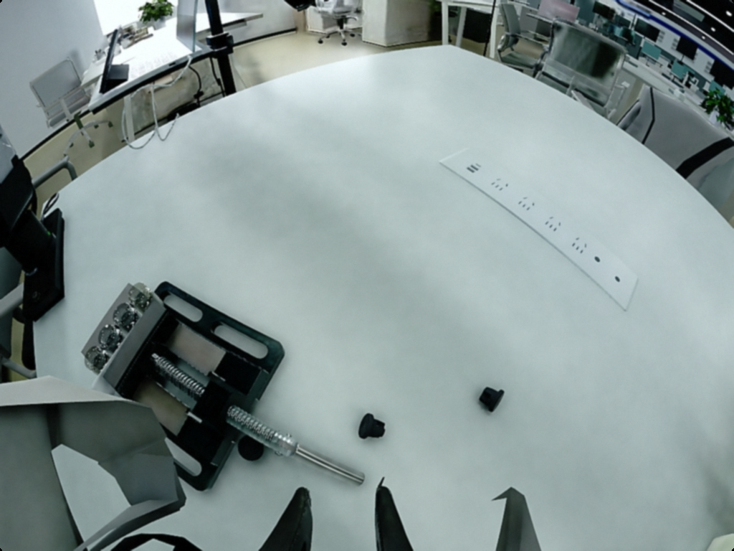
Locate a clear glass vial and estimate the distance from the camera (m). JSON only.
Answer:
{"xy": [140, 302], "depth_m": 0.201}

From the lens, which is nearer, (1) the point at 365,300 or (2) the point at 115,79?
(1) the point at 365,300

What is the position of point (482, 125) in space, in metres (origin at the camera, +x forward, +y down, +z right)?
(0.464, -0.251, 0.193)

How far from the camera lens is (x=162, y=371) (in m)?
0.189

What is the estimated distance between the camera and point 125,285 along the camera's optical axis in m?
0.272

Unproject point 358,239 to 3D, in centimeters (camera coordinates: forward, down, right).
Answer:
(31.0, -3.6, -0.8)

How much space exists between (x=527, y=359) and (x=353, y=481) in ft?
0.561

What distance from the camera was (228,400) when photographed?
175 mm

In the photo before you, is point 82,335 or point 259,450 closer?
point 259,450

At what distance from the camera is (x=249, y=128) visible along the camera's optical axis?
1.454 feet

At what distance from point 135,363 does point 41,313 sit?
23.7cm

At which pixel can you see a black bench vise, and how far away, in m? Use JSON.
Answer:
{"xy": [236, 369], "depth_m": 0.208}

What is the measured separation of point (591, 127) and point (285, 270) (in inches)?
28.10

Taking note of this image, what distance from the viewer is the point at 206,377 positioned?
22.5cm

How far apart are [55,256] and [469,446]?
504 millimetres

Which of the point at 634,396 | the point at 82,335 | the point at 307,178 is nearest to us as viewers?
the point at 634,396

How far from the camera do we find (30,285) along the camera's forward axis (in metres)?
0.239

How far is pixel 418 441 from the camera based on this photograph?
204 mm

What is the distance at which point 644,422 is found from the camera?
195mm
